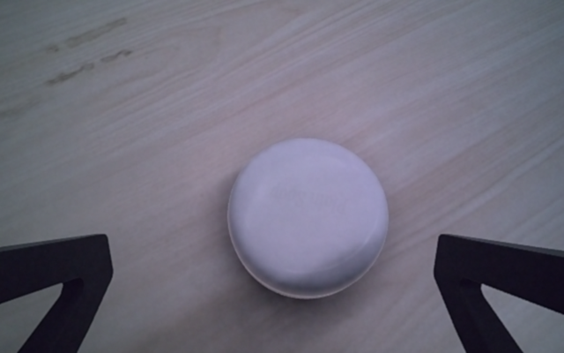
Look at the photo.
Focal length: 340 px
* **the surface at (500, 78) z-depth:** 20.3 centimetres
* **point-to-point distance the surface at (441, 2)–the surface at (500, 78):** 6.8 centimetres
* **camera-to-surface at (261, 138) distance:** 18.5 centimetres
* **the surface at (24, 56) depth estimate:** 20.5 centimetres
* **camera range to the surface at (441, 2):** 22.8 centimetres
